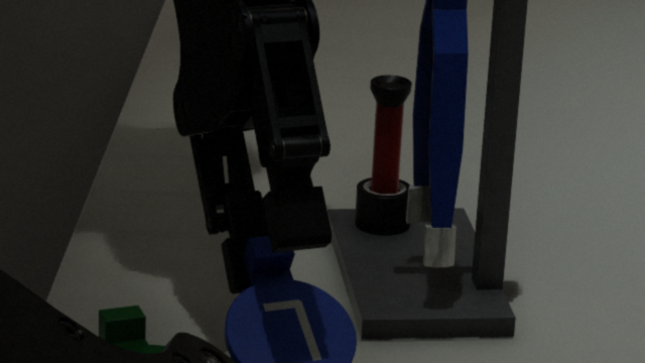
Q: depth of the plunger located at (392, 111)
Reply in plain English.
A: It's about 77 centimetres away.
Q: Let me know the depth of point (478, 176). Reply in plain English.
A: That's 86 centimetres.
Q: I want to know how far point (252, 46) is from the camera. Reply in plain English.
A: 63 centimetres, roughly.
Q: Between point (202, 148) and point (56, 74), which is further from where the shot was taken? Reply in plain English.
A: Point (56, 74) is the more distant one.
Q: From this vantage point, how far off is point (638, 253)? Reply in plain English.
A: Close to 80 centimetres.
Q: depth check: point (103, 284) vs point (386, 22), which is farther
Reply in plain English.
A: That's point (386, 22).
Q: Say how far point (56, 74) is from the plunger located at (392, 111). Reply in plain English.
A: 44 centimetres
